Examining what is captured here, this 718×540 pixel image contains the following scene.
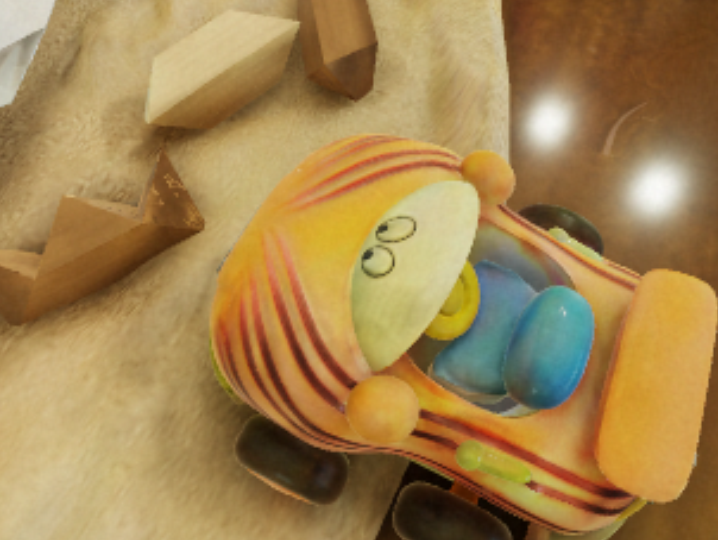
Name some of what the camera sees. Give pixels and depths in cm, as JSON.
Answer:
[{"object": "orange toy car", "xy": [414, 260], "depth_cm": 13.0}]

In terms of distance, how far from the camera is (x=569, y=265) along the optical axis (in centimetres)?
15.0

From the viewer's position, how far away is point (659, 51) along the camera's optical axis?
9.36 inches

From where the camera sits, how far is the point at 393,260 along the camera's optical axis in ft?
0.435

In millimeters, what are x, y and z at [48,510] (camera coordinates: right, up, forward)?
(-76, -58, 174)

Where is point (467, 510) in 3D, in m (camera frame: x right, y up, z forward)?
(0.026, -0.053, 0.150)

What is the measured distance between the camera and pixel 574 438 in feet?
0.445

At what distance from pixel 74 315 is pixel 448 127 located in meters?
0.130

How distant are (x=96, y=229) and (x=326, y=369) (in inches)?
3.68

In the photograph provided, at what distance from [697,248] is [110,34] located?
0.225 meters

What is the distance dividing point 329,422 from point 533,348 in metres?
0.046

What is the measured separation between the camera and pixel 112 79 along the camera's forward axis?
0.226 metres

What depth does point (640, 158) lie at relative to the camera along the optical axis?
0.715ft

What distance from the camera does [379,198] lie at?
0.145m

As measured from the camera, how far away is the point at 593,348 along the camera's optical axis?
14.2 centimetres
